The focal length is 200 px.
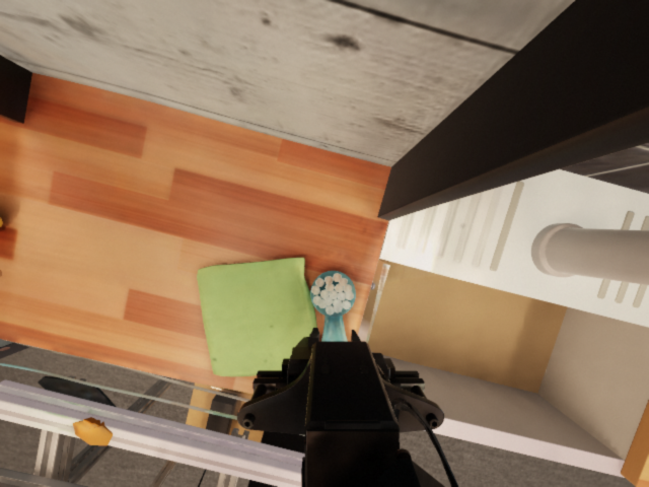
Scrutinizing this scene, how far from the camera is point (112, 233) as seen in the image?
18.3cm

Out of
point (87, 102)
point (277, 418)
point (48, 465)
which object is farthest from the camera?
point (48, 465)

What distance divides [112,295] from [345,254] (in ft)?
0.721

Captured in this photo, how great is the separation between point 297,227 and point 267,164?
6.2 centimetres

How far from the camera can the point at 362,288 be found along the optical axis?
18.8cm

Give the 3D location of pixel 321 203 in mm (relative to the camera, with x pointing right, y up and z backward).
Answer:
(-2, 36, -182)

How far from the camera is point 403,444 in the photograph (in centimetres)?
76.8

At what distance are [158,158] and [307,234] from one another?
148 mm

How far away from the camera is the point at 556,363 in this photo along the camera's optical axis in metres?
0.291

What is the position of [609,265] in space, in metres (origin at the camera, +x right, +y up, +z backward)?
(0.200, -0.015, -0.141)

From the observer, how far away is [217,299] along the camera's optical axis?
0.183 m

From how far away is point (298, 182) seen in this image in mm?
181

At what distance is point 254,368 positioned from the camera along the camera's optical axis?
18.7 cm

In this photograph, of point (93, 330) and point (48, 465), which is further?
point (48, 465)

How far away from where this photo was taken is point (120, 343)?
0.623 feet

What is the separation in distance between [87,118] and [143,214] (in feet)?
0.308

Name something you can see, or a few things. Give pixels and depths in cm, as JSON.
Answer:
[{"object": "light blue brush", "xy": [331, 285], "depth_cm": 16.5}]

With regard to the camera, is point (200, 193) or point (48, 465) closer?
point (200, 193)
